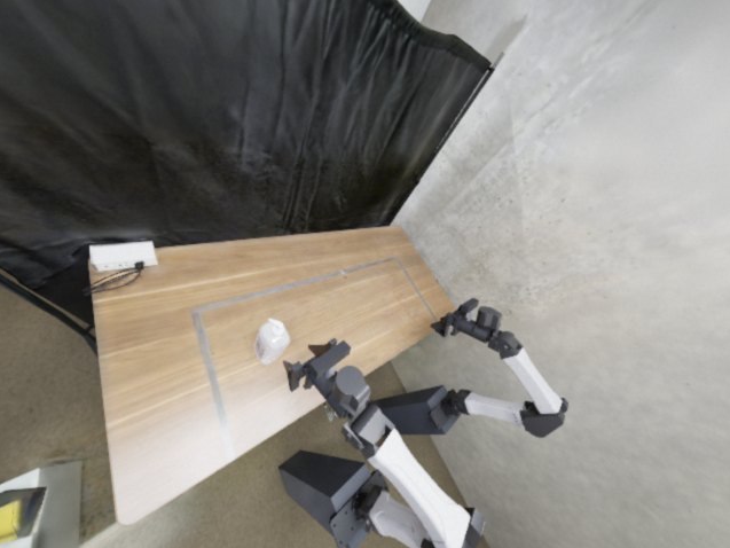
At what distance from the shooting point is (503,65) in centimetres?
100.5

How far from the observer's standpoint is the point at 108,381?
578 millimetres

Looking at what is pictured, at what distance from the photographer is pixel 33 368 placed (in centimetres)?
107.0

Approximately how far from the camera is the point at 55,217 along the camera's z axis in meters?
0.558

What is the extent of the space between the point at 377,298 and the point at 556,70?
1.198 m

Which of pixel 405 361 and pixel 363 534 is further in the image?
pixel 405 361

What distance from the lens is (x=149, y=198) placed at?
2.081 ft

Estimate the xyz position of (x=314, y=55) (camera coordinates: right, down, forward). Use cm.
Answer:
(-12.7, -54.8, 55.9)

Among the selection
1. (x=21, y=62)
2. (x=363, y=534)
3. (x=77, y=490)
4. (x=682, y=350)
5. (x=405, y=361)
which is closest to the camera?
(x=21, y=62)

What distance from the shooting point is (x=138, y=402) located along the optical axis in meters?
0.582

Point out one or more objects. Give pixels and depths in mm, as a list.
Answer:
- white power outlet box [104,253]: 676 mm
- large plastic dispenser [265,339]: 632 mm

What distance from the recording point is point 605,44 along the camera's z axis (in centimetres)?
78.3

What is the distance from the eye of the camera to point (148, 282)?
0.729 m

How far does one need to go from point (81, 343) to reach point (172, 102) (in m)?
1.483

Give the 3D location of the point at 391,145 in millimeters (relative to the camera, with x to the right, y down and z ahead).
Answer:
(113, -560, 966)

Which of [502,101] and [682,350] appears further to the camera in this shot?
[502,101]

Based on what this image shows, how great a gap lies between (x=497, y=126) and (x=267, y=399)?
4.922 ft

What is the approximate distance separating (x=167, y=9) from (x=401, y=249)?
126.8 centimetres
